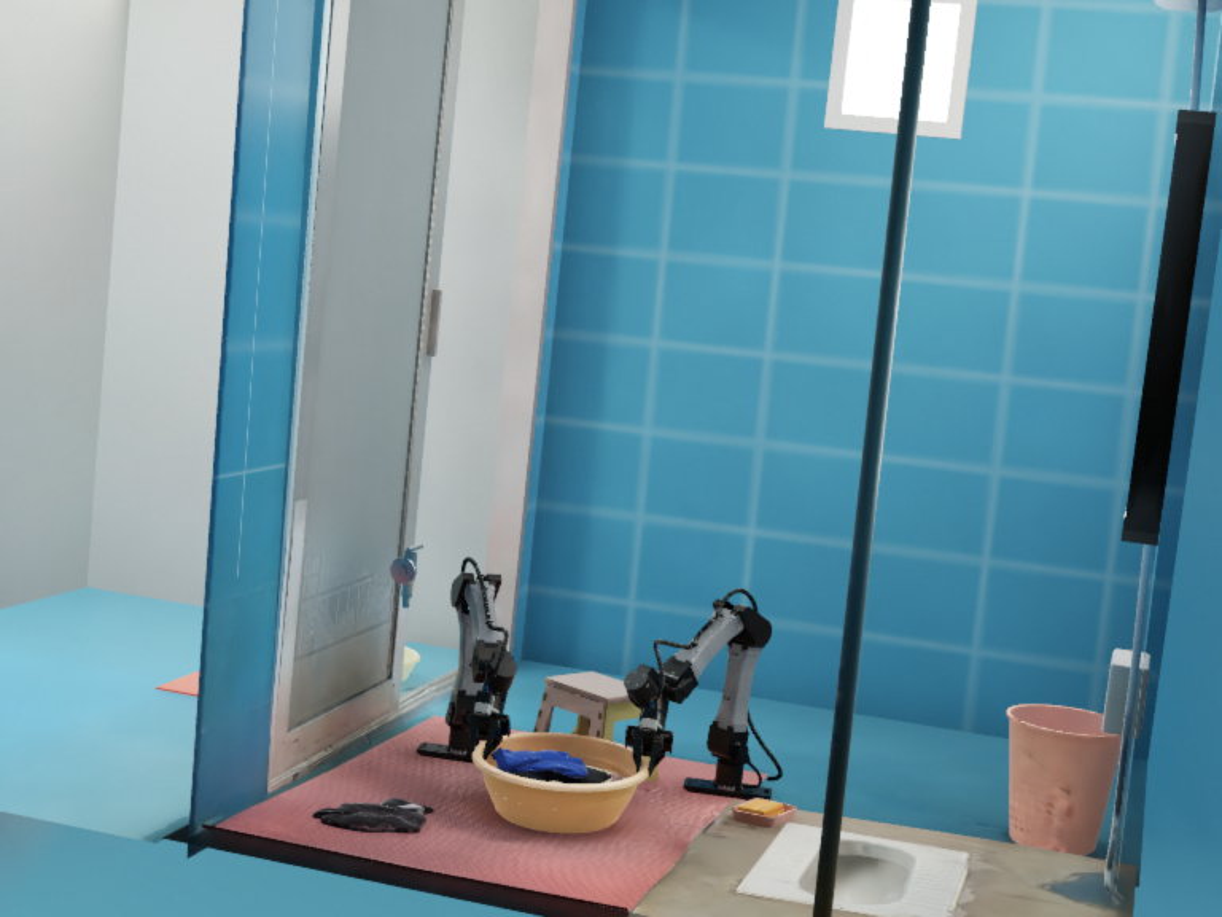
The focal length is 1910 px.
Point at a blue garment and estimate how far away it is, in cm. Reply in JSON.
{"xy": [537, 761], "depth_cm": 397.9}
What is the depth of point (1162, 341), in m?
3.18
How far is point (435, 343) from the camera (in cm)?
454.3
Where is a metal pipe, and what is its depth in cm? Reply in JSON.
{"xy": [869, 487], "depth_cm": 324.7}
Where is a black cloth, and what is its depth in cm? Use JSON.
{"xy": [389, 811], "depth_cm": 389.8}
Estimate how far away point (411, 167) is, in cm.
433.8
